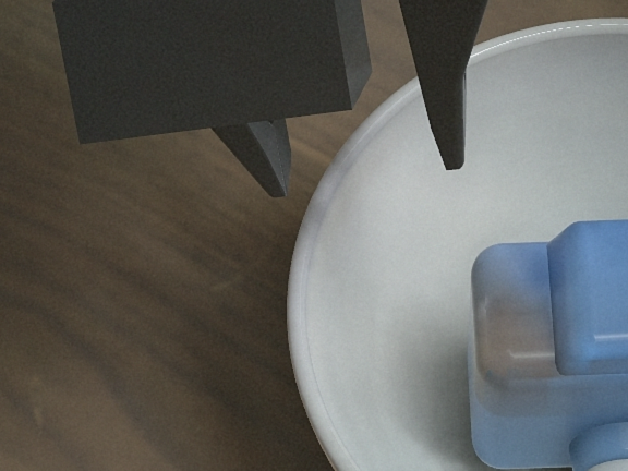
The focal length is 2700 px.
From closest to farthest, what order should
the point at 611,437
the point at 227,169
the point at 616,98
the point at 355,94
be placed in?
the point at 355,94 → the point at 611,437 → the point at 616,98 → the point at 227,169

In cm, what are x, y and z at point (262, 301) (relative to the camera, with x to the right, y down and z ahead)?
(-1.2, 1.6, 64.0)

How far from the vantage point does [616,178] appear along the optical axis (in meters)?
0.623

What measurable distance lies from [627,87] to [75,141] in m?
0.140

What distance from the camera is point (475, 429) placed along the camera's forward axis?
58.8cm

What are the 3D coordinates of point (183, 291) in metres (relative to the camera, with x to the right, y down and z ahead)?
(-0.031, 0.013, 0.642)

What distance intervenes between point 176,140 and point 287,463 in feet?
0.301

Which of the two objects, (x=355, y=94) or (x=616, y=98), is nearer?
(x=355, y=94)

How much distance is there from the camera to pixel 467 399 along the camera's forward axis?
612 millimetres

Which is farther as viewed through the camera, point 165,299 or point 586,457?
point 165,299

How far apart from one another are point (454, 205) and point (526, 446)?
6.2 centimetres

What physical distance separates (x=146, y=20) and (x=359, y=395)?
205 millimetres

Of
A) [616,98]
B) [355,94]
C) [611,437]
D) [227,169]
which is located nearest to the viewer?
[355,94]

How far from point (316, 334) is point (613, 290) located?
6.5cm

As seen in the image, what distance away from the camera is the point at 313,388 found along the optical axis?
1.826 feet

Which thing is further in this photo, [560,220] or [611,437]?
[560,220]

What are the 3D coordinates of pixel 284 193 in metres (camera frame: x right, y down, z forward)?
(-0.006, -0.008, 0.535)

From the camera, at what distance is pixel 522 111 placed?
2.009ft

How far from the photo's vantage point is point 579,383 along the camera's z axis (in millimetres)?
560

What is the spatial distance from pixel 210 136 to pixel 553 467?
0.127 m

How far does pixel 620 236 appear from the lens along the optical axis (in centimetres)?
56.2

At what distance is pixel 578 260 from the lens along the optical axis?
560 mm

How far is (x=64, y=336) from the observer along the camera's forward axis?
0.637 meters
